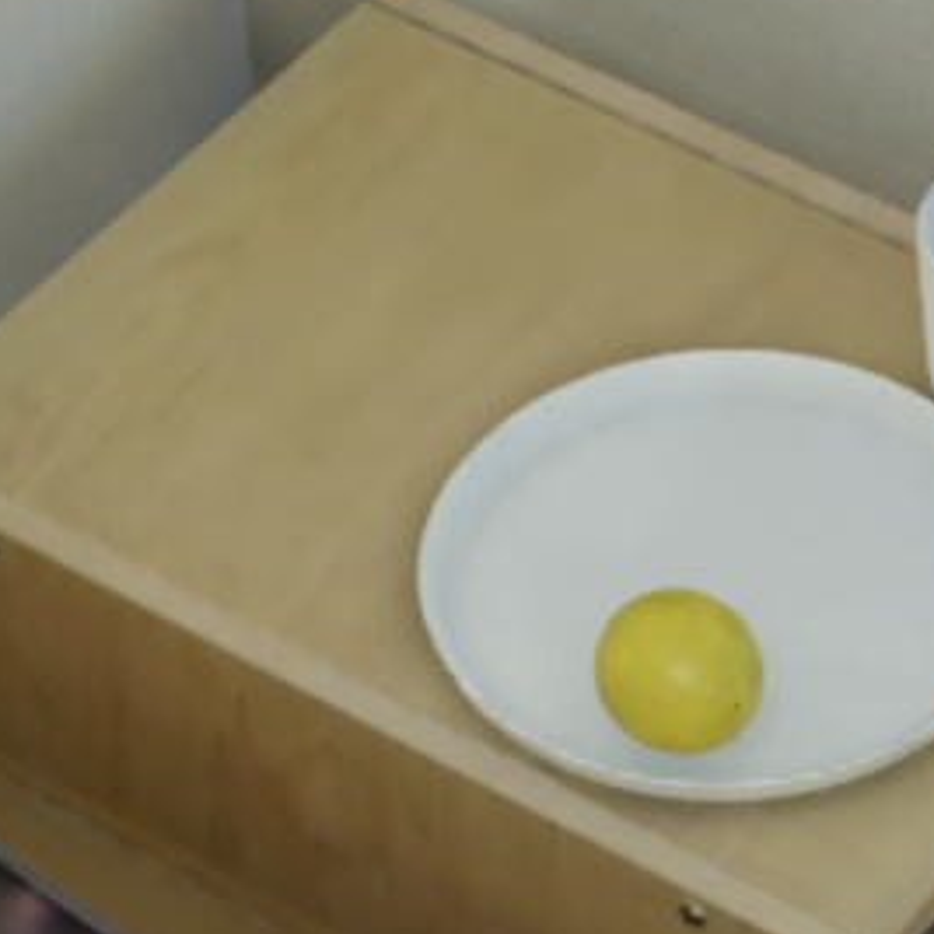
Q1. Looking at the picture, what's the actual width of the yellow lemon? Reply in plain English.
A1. About 0.2 ft, judging by the image.

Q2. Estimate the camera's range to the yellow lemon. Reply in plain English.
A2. That's 9.1 ft.

